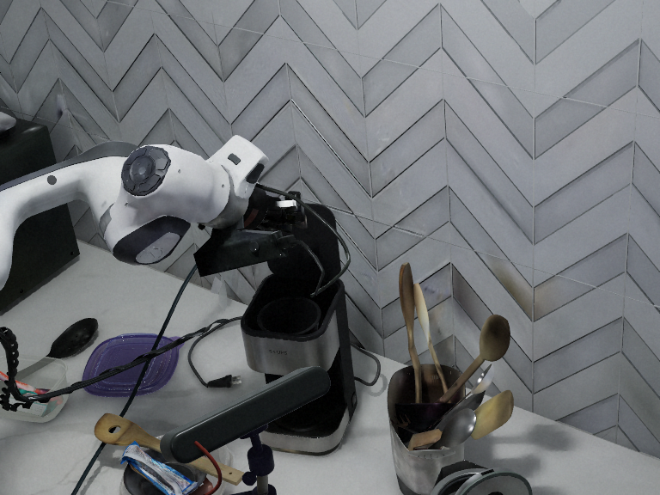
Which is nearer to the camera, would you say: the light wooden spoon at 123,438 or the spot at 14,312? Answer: Between the light wooden spoon at 123,438 and the spot at 14,312, the lens is nearest to the light wooden spoon at 123,438.
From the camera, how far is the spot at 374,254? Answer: In this image, the depth of the spot at 374,254 is roughly 1.95 m.
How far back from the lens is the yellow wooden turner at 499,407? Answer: By my estimate, the yellow wooden turner at 499,407 is 1.59 m from the camera.
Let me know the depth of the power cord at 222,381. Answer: The distance from the camera to the power cord at 222,381 is 2.03 m.
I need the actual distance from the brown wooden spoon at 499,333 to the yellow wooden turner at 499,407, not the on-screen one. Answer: Going straight from the brown wooden spoon at 499,333 to the yellow wooden turner at 499,407 covers 0.11 m.
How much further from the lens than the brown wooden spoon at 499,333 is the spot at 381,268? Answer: In this image, the spot at 381,268 is behind the brown wooden spoon at 499,333 by roughly 0.32 m.
